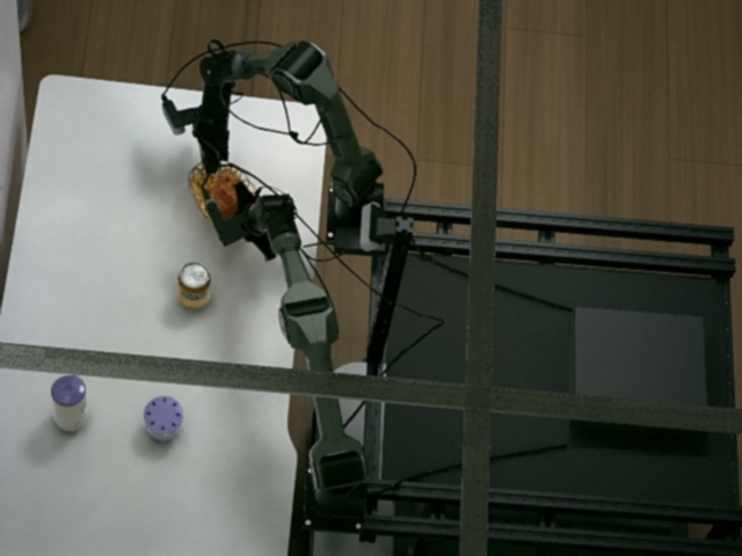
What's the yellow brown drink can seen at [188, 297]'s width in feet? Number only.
0.2
